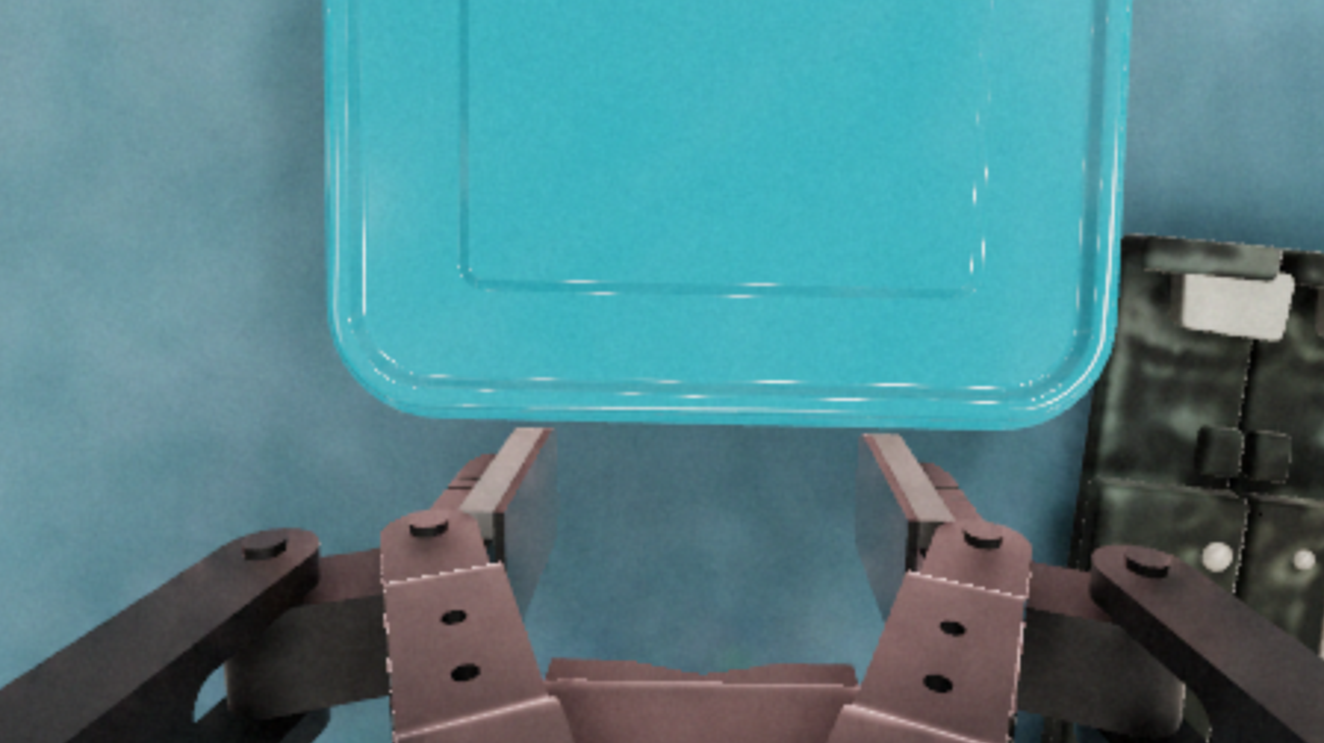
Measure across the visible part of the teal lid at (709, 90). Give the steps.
True size ~ 13.7 cm
Edge pixels: (324, 83), (1125, 98)
Apparent size = sqrt((1125 - 324)**2 + (98 - 83)**2) = 801 px
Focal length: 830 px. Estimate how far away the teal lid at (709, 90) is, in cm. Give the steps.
Distance from the camera = focal length * true size / apparent size = 830 * 13.7 / 801 = 14.2 cm
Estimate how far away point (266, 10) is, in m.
0.178
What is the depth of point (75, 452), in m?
0.189
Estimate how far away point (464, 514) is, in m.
0.113
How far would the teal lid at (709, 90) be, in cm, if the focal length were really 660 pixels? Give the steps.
Distance from the camera = focal length * true size / apparent size = 660 * 13.7 / 801 = 11.3 cm
